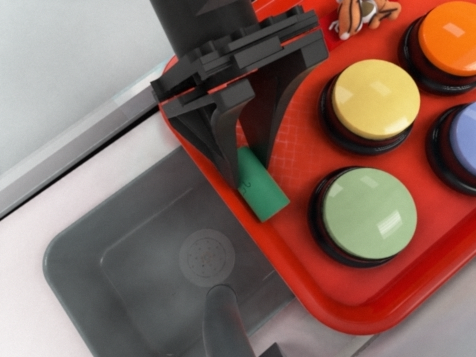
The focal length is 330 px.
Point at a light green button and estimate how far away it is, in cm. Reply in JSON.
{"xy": [369, 215], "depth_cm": 24.8}
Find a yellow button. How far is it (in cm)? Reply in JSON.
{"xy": [371, 92], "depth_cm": 27.0}
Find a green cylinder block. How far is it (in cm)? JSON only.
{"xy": [264, 204], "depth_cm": 26.1}
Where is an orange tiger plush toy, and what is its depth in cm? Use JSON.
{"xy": [347, 24], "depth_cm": 29.5}
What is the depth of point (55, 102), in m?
0.34
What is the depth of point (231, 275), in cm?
35.6
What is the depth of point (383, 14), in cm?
30.9
